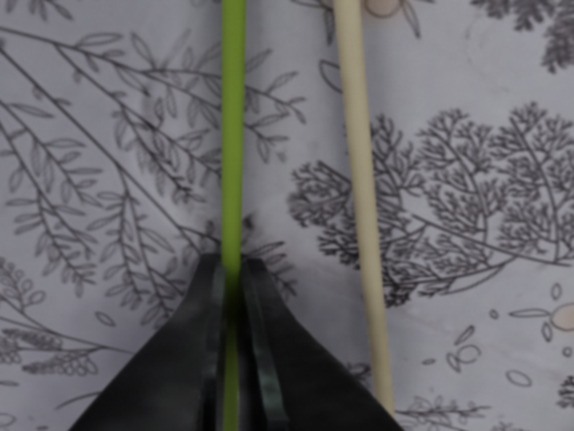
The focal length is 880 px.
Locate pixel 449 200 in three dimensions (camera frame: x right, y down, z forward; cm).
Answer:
(3.6, -0.3, 19.8)

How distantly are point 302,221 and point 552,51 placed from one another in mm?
63

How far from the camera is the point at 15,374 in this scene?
8.87 inches

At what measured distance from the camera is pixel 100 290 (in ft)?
0.688

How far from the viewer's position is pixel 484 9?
0.565ft

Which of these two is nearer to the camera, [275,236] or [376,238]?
[376,238]

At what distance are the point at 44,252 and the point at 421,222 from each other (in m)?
0.087

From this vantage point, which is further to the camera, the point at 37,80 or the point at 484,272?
the point at 484,272

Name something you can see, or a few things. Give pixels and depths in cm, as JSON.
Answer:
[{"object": "cream hanger", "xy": [352, 64], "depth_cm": 15.7}]

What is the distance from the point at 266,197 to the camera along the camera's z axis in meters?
0.195

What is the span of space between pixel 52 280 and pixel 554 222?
117mm

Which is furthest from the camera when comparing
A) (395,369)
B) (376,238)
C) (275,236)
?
(395,369)

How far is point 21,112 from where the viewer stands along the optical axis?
7.12 inches

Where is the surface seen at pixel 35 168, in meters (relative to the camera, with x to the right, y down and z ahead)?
(-0.055, -0.010, 0.189)

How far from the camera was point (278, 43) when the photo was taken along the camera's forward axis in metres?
0.174

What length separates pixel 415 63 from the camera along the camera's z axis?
0.584 ft

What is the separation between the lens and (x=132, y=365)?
0.155 m

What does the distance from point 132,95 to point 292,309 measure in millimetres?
68
